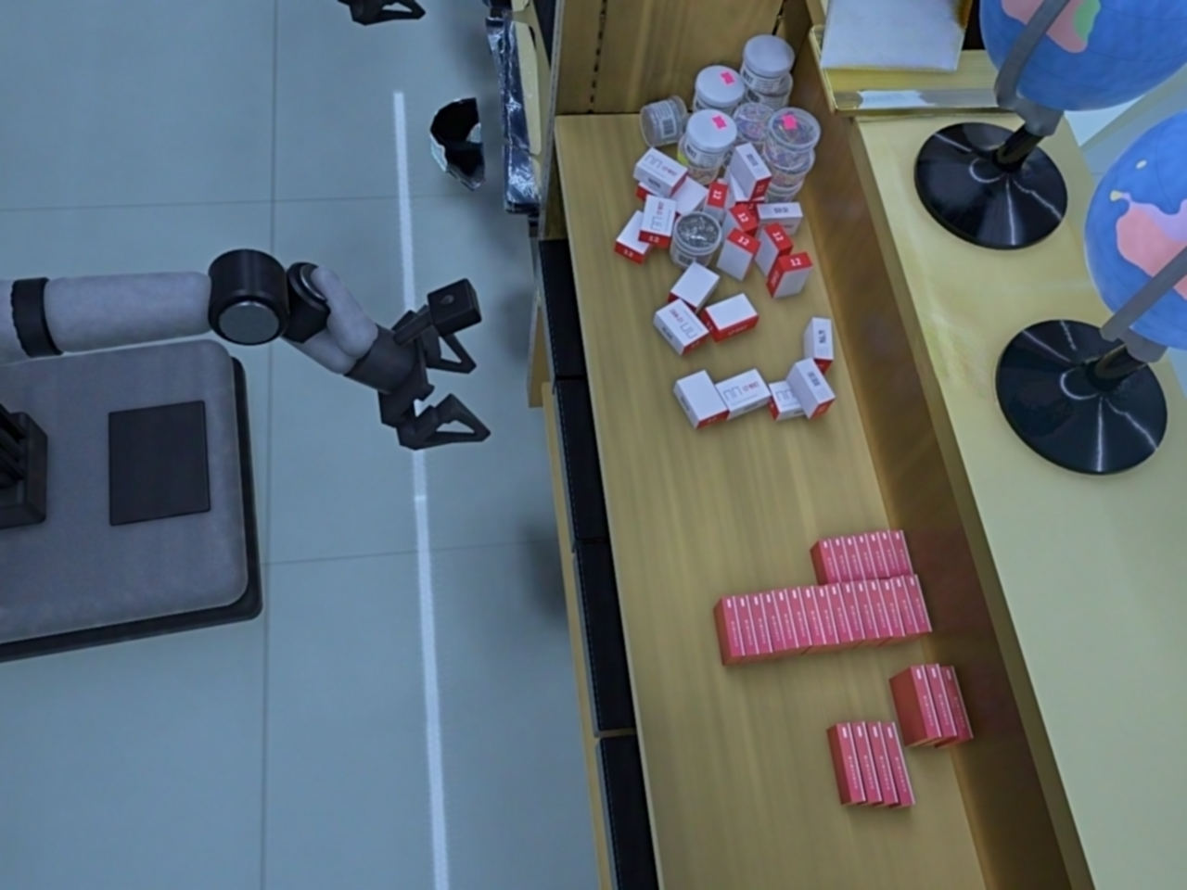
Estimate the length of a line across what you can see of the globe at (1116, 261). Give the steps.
Physical size ~ 23.2 cm
Endpoints: (1062, 468), (1152, 127)
Size in pixels = sqrt((1152 - 1062)**2 + (468 - 127)**2) = 353 px
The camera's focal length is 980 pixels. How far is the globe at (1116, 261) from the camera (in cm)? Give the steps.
Depth = focal length * physical size / size in pixels = 980 * 23.2 / 353 = 64.4 cm
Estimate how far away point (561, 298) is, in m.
1.38
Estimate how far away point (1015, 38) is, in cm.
64.5
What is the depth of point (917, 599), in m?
0.94
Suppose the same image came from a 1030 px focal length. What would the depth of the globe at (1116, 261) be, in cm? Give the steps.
Depth = focal length * physical size / size in pixels = 1030 * 23.2 / 353 = 67.7 cm
